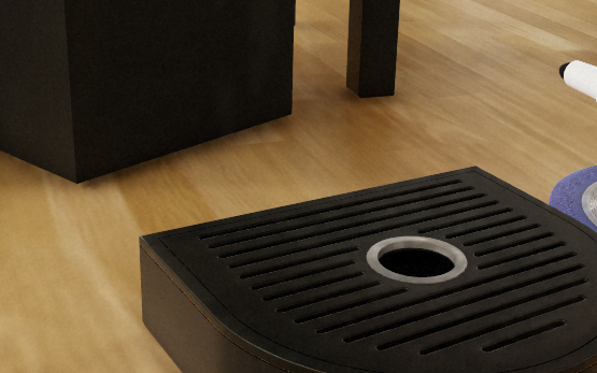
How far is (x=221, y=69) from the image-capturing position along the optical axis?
1.337 ft

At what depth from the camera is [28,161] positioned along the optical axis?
1.267ft

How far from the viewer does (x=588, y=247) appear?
26.2 centimetres

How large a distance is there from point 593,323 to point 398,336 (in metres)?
0.05

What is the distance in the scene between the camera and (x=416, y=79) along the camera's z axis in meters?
0.53

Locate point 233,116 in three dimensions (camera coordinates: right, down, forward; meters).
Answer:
(-0.028, -0.031, 0.422)

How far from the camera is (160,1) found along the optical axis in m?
0.37

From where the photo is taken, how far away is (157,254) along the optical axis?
0.26 m

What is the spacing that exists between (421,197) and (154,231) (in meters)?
0.10

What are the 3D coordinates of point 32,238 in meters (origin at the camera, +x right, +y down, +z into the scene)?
(-0.089, 0.017, 0.333)

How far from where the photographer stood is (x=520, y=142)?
433 millimetres

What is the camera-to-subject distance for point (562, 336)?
0.22 meters

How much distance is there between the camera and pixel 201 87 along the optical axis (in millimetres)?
402

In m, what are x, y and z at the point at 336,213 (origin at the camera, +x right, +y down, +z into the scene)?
(0.012, 0.008, 0.281)
